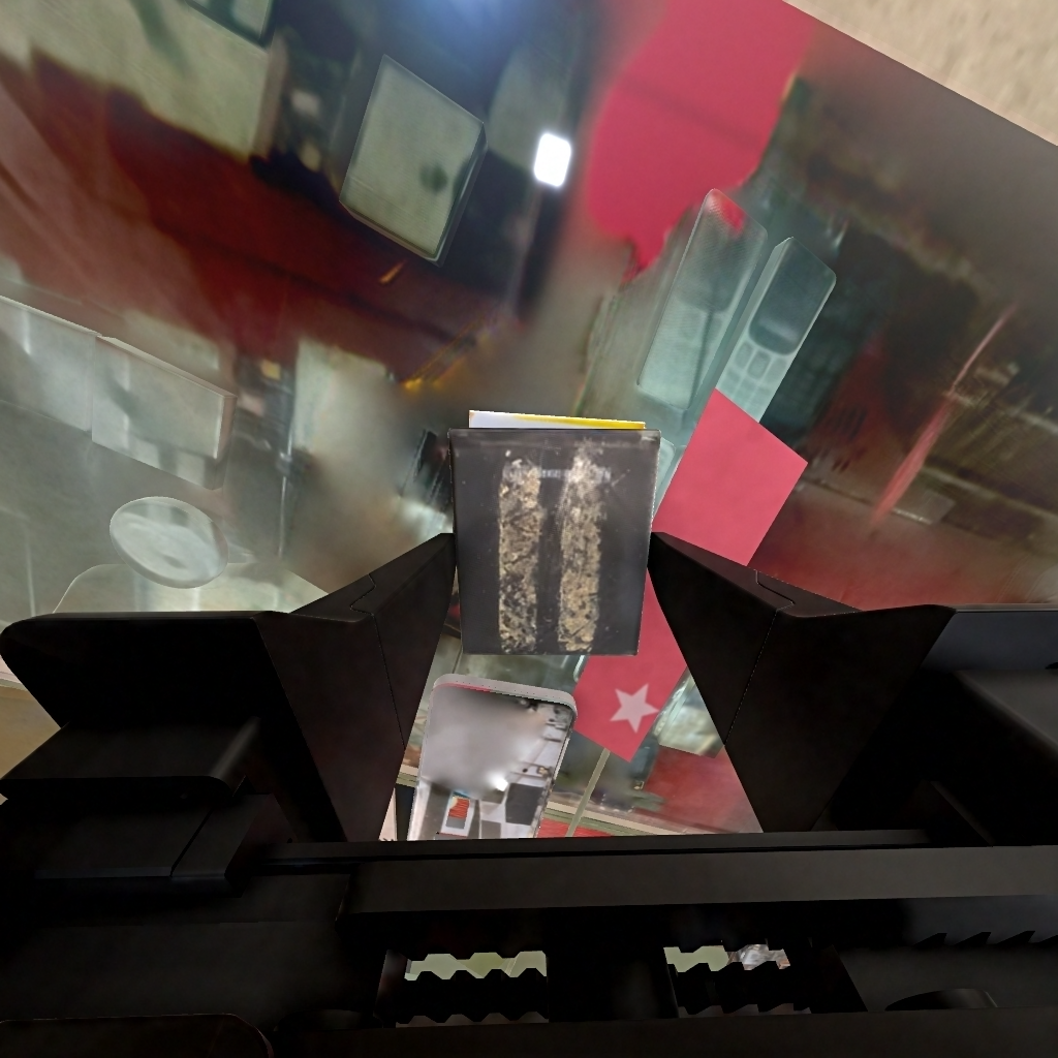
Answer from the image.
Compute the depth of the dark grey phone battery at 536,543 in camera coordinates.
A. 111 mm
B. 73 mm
A.
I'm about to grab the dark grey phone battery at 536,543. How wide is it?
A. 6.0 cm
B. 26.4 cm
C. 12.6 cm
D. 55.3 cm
A.
